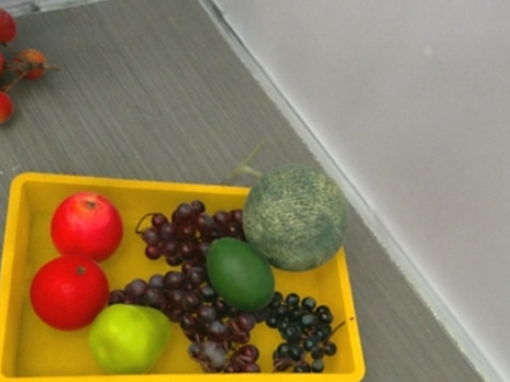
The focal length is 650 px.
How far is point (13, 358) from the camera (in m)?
0.655
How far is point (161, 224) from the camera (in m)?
0.749
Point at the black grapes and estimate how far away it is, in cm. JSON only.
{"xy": [306, 321], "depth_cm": 72.6}
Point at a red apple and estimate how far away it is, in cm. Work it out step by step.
Location: (85, 229)
Endpoints: (51, 217), (123, 234)
Apparent size = √((123 - 51)² + (234 - 217)²) = 74 px
Real size ≈ 7.6 cm
Distance = focal length × real size / apparent size = 650 × 7.6 / 74 = 66.8 cm
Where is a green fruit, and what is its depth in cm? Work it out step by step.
Location: (125, 345)
Endpoints: (90, 329), (163, 351)
Apparent size = √((163 - 90)² + (351 - 329)²) = 76 px
Real size ≈ 7.7 cm
Distance = focal length × real size / apparent size = 650 × 7.7 / 76 = 65.9 cm
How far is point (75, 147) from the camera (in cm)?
82.7
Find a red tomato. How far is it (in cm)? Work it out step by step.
Location: (64, 289)
Endpoints: (41, 320), (98, 264)
Apparent size = √((98 - 41)² + (320 - 264)²) = 80 px
Real size ≈ 8.0 cm
Distance = focal length × real size / apparent size = 650 × 8.0 / 80 = 65.0 cm
